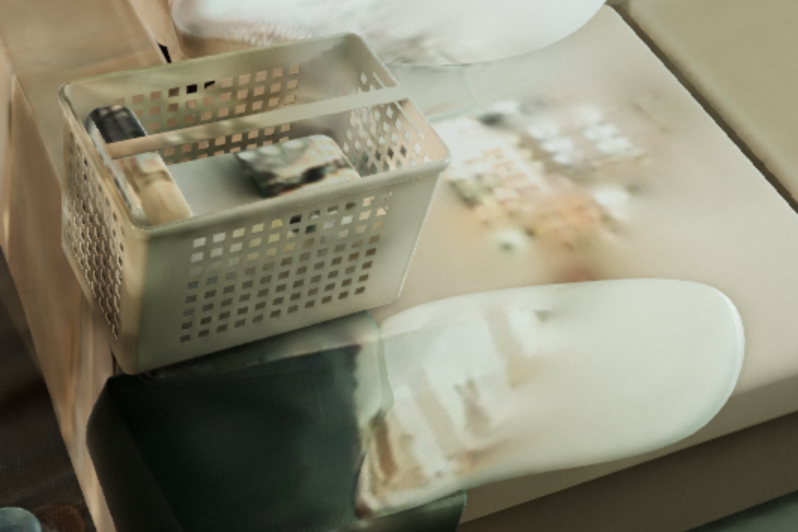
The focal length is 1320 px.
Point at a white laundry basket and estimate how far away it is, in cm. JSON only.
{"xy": [145, 325], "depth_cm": 165.0}
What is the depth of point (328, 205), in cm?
164.8
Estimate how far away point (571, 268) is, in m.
1.994
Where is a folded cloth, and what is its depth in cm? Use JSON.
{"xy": [200, 519], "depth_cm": 159.9}
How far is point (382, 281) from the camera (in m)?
1.832
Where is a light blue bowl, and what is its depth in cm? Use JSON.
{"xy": [2, 529], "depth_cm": 225.1}
